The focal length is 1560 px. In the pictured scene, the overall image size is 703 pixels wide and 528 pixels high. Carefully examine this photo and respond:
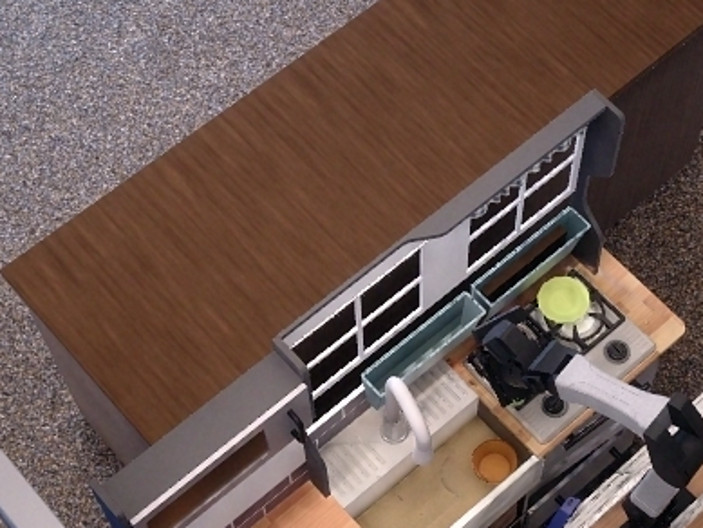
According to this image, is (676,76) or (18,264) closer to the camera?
(18,264)

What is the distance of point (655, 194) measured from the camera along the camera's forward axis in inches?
142.37

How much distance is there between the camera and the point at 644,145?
3.333m

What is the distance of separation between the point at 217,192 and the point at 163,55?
42.02 inches

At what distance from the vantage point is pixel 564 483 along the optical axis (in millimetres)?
3107

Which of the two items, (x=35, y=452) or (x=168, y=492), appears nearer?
(x=168, y=492)

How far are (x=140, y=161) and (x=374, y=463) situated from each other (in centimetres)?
123.3

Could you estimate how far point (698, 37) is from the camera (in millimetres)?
3092

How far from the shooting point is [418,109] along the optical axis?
294.2 cm

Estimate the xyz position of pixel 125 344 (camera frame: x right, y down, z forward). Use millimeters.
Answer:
(-393, 140, 2736)

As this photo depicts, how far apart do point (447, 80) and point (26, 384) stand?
3.889 ft

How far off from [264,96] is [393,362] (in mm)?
594

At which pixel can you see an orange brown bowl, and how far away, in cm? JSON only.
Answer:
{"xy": [488, 460], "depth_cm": 286.0}

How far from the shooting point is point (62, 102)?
379.2 cm

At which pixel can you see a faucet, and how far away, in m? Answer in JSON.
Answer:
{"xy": [398, 398], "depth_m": 2.568}

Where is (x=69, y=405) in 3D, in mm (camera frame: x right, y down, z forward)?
(-613, 309, 3421)

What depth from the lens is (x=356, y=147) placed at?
290.8 centimetres

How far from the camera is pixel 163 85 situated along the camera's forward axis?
12.480ft

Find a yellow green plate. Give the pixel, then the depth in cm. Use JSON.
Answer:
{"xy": [557, 295], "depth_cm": 287.4}

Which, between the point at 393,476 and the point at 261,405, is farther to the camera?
the point at 393,476
